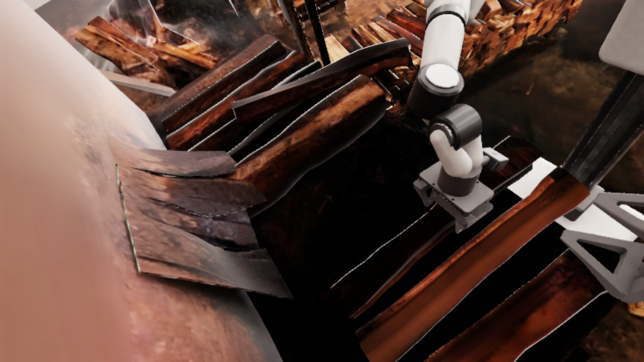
Say the depth of pixel x=101, y=263. (in inches) Digits only.
12.0
Say the depth of the brown wood slab @ x=211, y=93. (in inches) Digits only.
39.0
Say the depth of pixel x=466, y=274. (in inches) Digits only.
20.8
Say the depth of the long plank @ x=480, y=252. (in inches) Digits only.
21.2
Say the depth of the wooden slab @ x=290, y=93. (in inches) Digits only.
32.5
